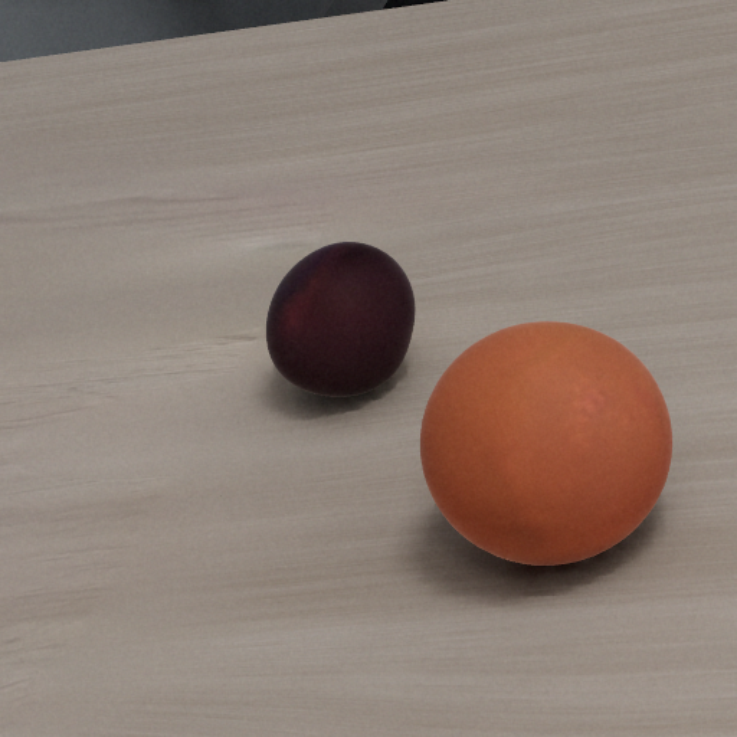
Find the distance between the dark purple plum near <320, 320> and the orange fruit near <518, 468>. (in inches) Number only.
6.0
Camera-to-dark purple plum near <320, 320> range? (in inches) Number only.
38.3
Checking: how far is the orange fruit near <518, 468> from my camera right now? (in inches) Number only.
33.1
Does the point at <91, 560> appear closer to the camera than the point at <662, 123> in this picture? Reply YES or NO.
YES
